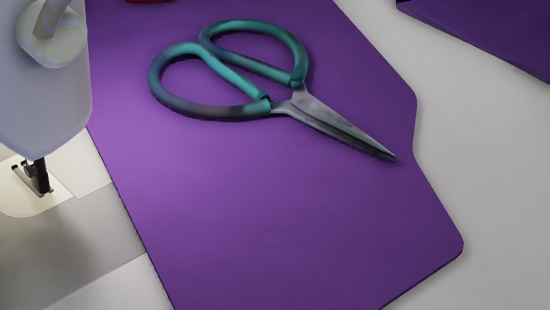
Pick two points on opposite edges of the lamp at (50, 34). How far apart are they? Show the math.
Actual size: about 3.4 cm
Opposite edges: (15, 34), (87, 34)
Apparent size = 87 - 15 = 72 px
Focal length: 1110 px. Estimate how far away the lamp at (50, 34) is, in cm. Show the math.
Depth = focal length * actual size / apparent size = 1110 * 3.4 / 72 = 52.4 cm
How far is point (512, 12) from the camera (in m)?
0.80
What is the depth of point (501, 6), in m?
0.80
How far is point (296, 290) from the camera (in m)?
0.61
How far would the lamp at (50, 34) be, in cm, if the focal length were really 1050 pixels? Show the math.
Depth = focal length * actual size / apparent size = 1050 * 3.4 / 72 = 49.6 cm
